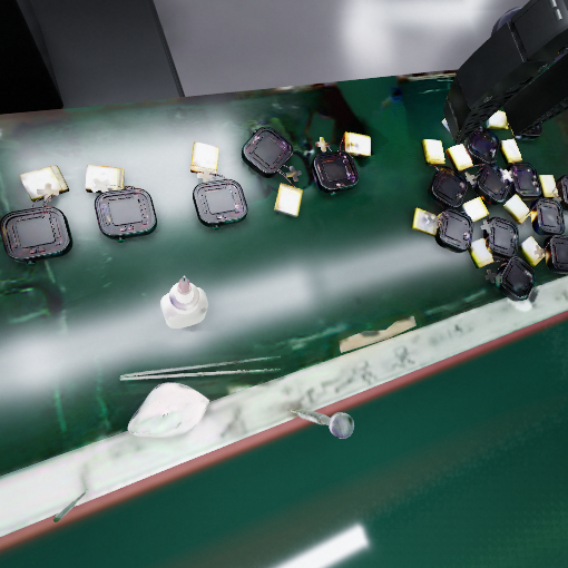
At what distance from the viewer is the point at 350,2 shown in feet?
4.425

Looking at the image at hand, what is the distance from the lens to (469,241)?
399 mm

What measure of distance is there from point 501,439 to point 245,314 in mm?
295

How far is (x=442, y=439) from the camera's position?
350 mm

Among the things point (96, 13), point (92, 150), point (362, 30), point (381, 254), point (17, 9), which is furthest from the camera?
point (362, 30)

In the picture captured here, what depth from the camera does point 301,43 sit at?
4.091 feet

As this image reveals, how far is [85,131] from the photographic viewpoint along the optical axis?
0.330 meters

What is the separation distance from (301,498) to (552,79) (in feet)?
1.213

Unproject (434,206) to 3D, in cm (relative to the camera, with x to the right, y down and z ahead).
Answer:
(16.9, -8.5, 41.1)

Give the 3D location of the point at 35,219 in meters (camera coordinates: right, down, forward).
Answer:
(-0.197, -0.050, 0.292)

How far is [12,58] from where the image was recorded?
0.536m

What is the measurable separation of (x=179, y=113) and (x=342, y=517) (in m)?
0.401

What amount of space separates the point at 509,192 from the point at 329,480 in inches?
15.40

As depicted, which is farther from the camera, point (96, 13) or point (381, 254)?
point (96, 13)

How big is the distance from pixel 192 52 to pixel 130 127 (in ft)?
3.178

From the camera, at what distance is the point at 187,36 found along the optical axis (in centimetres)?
114.1

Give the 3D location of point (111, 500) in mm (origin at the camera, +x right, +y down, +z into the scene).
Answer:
(-131, 166, 269)

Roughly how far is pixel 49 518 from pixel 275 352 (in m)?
0.208

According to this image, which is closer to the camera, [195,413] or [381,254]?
[195,413]

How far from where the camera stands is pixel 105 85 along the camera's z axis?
2.239 ft

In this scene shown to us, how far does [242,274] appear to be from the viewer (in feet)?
1.098

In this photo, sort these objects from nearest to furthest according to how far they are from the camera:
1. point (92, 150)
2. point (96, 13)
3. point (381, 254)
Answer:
point (92, 150), point (381, 254), point (96, 13)

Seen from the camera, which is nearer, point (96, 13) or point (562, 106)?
point (562, 106)
